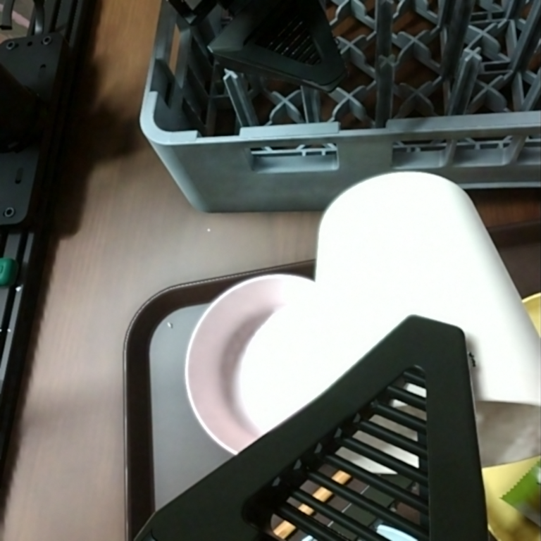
how far is it point column 5, row 151 to the grey dishwasher rack seen at column 263, row 180
Answer in m. Format: JSON
Answer: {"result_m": 0.239}
What depth does the camera see point column 5, row 151 at in m? Format: JSON
Answer: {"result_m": 0.415}
Along the viewing direction, how far away is point column 360, row 488 in m? Format: JSON
Answer: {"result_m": 0.315}
If you measured straight from point column 360, row 488 to point column 517, row 238 with a ruler, what would you get in m? Format: JSON
Answer: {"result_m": 0.207}
i need the depth for point column 290, row 32
Answer in m. Format: JSON
Answer: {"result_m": 0.252}
How far off is point column 288, row 194 from point column 47, row 158 in m? Format: JSON
Answer: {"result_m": 0.232}
